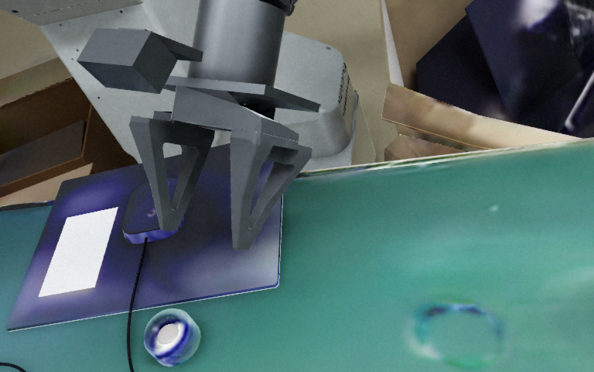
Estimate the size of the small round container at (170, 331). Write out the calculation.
True size: about 3.6 cm
Opposite edges: (152, 356), (191, 317)
Apparent size = sqrt((191 - 152)^2 + (356 - 317)^2) = 55 px
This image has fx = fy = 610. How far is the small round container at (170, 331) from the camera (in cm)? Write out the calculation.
Depth = focal length * true size / apparent size = 610 * 3.6 / 55 = 39.9 cm
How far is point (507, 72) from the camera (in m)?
0.913
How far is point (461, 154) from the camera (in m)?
0.473
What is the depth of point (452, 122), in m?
0.617
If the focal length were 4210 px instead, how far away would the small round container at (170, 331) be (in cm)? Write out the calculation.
Depth = focal length * true size / apparent size = 4210 * 3.6 / 55 = 275.6 cm
